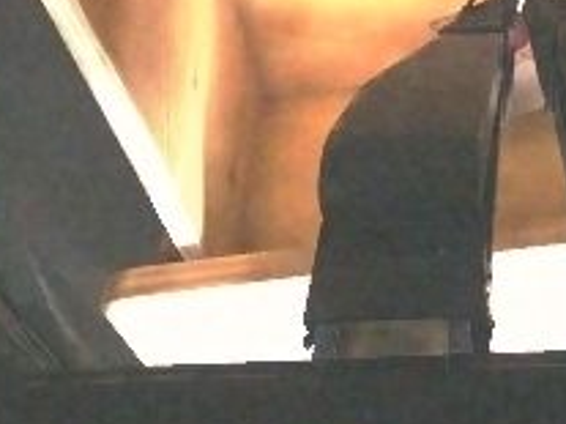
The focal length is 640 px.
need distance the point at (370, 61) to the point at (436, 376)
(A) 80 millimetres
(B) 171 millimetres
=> B
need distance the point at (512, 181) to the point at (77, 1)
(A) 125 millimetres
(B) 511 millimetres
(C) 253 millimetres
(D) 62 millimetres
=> A
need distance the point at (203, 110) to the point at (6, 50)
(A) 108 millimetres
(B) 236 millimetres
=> A
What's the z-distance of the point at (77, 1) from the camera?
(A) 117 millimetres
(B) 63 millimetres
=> A
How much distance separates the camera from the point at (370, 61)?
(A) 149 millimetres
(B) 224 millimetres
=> B
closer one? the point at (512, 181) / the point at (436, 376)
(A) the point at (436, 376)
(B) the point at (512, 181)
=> A
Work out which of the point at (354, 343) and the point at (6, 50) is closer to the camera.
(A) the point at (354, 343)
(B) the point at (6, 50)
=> A
